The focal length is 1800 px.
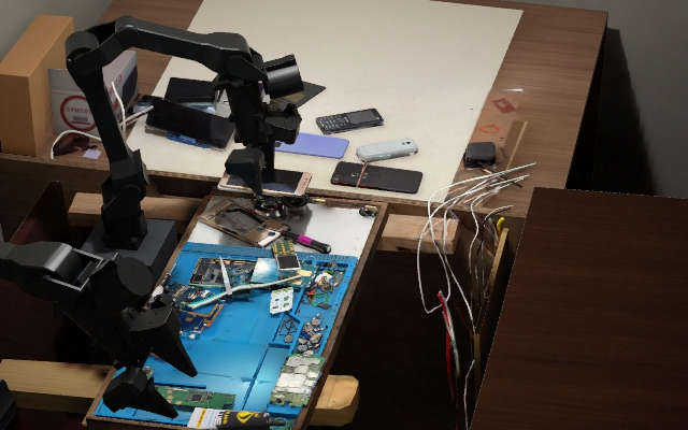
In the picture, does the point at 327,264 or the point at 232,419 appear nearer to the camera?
the point at 232,419

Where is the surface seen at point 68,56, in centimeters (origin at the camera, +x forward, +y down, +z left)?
(293.5, -25.9, 45.1)

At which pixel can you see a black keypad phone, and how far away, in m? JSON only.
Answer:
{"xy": [346, 126], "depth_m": 3.440}

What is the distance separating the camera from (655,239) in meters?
3.097

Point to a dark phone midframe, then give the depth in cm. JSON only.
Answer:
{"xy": [209, 271], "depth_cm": 307.1}

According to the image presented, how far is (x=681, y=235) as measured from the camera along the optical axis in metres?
3.101

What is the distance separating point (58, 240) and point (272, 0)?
0.921m

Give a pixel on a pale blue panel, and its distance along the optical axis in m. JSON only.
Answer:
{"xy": [269, 264], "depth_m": 3.066}

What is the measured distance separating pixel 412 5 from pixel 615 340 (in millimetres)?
1253

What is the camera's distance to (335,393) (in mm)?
2824

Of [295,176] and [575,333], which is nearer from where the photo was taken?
[575,333]

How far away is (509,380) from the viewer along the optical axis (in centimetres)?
280.5

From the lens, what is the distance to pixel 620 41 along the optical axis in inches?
156.97

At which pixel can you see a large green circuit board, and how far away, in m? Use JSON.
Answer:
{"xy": [169, 391], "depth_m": 2.802}

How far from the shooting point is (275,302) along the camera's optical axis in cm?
298.5

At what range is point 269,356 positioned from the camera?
2878 mm

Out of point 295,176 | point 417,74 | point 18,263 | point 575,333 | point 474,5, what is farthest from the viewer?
point 474,5

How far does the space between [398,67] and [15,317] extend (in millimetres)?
1010

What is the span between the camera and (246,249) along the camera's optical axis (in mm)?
3126

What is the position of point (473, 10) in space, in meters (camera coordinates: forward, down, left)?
(3.886, -0.443, -0.280)

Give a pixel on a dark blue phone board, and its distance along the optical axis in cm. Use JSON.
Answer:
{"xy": [183, 294], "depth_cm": 302.1}

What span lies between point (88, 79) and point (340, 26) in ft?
3.186
